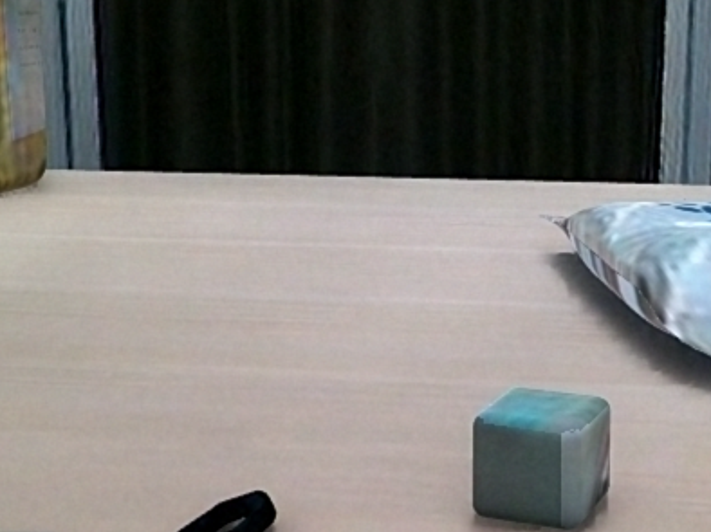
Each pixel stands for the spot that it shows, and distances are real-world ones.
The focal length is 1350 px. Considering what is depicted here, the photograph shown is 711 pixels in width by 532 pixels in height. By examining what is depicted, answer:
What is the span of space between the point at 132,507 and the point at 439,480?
73mm

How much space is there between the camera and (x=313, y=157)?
1178 millimetres

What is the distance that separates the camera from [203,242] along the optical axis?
0.606m

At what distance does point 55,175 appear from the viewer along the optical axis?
789 mm

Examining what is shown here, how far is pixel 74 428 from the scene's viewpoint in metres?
0.374

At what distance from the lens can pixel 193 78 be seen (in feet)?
3.837

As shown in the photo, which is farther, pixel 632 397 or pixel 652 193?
pixel 652 193

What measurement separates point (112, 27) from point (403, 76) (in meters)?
0.251

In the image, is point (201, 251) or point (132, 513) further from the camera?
point (201, 251)

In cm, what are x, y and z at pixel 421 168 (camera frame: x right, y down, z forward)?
(5.8, -8.5, 117.8)

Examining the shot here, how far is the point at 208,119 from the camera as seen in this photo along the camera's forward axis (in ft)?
3.865

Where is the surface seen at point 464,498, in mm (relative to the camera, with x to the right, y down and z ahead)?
(26, 55, 321)

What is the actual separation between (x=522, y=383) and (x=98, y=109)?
33.07 inches

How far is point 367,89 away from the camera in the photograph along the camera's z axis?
1.162 meters

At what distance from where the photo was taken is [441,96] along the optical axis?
1.161 m

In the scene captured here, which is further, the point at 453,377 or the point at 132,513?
the point at 453,377

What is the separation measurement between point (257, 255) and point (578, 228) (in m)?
0.149
